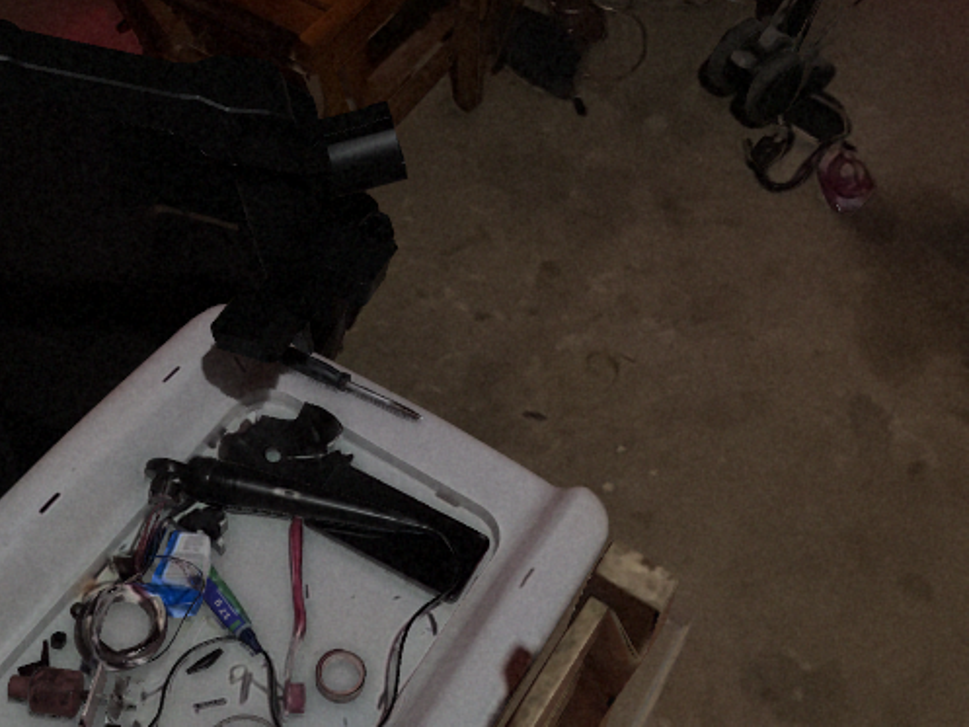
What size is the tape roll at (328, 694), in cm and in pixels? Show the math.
Actual size ≈ 4.1 cm
Opposite edges: (341, 649), (341, 703)
Size in pixels = 703 - 649 = 54 px
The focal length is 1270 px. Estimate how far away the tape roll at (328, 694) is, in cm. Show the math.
Distance = focal length · actual size / size in pixels = 1270 · 4.1 / 54 = 96.4 cm
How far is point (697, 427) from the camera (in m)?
1.74
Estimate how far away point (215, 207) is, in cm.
172.6
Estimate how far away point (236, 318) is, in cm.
100.7
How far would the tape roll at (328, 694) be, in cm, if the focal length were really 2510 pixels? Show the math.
Distance = focal length · actual size / size in pixels = 2510 · 4.1 / 54 = 190.6 cm
